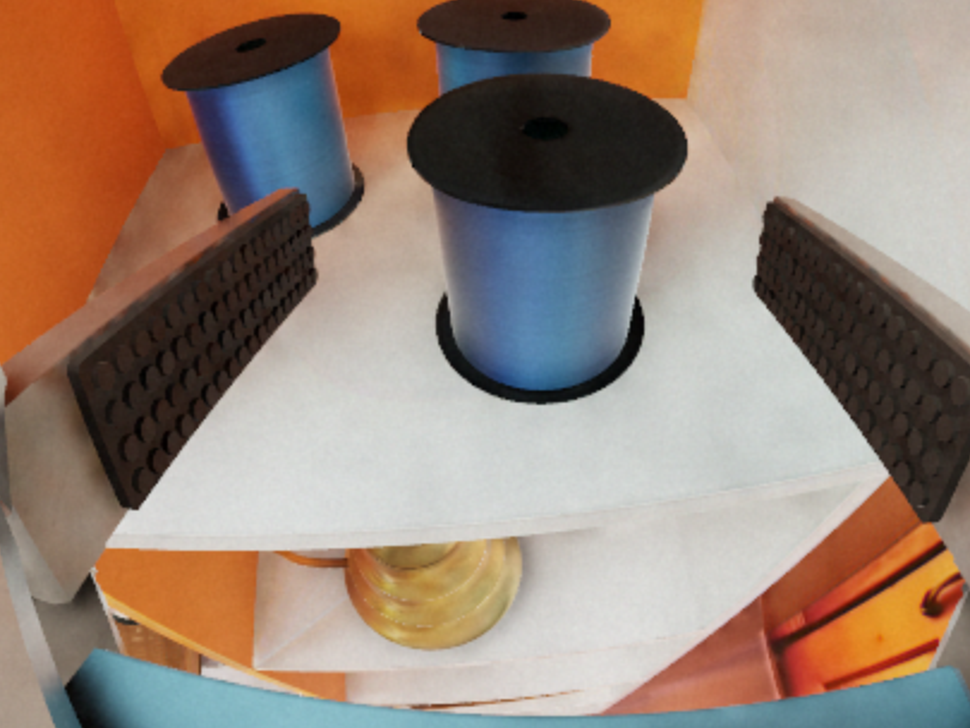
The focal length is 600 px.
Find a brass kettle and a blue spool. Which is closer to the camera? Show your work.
Brass kettle: pixel (408, 602), depth: about 39.4 cm
Blue spool: pixel (559, 197), depth: about 16.2 cm
Compare the depths: 16.2 < 39.4
Answer: blue spool
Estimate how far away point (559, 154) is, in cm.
17.9
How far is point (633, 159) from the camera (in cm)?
17.7
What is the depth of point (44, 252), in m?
0.231
